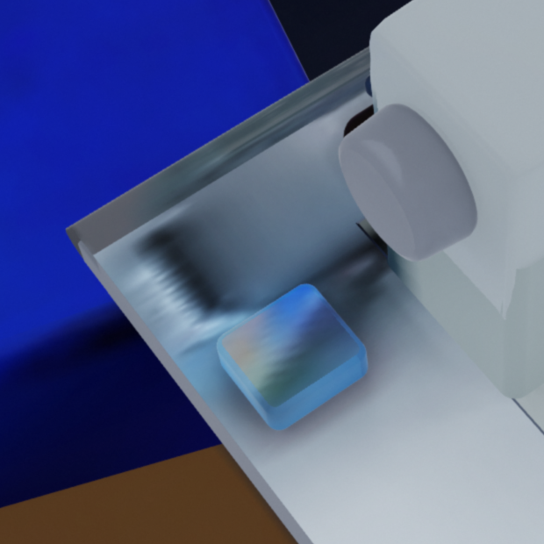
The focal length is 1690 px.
The true width of the small blue box is 70 mm.
Checking the grey knob against the small blue box, the farther from the camera turns out to be the small blue box.
